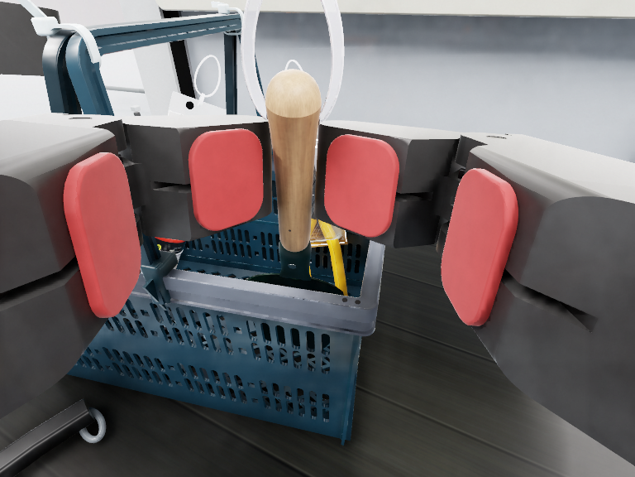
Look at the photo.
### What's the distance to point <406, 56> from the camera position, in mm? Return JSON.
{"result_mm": 392}

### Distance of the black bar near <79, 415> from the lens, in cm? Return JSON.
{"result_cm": 26.9}

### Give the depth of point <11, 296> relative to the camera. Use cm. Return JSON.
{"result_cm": 5.9}

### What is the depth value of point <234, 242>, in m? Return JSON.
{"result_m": 0.407}

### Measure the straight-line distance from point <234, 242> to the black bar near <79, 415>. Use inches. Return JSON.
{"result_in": 8.3}

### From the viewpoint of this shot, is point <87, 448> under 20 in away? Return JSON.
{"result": true}

